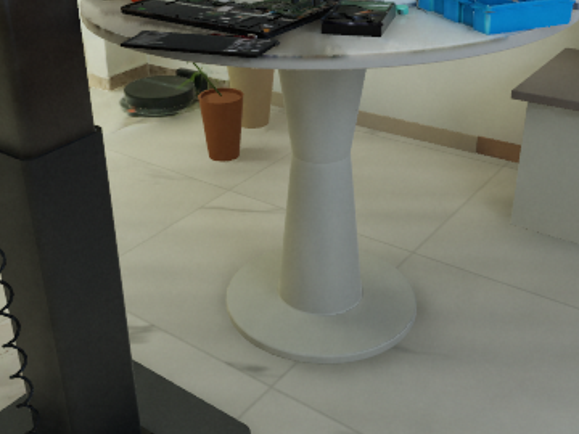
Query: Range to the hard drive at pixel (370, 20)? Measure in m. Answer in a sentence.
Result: It's about 1.20m away.
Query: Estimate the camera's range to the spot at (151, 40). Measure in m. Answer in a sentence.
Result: It's 1.19m away.
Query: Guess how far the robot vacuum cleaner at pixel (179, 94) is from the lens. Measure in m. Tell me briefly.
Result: Around 3.18m.
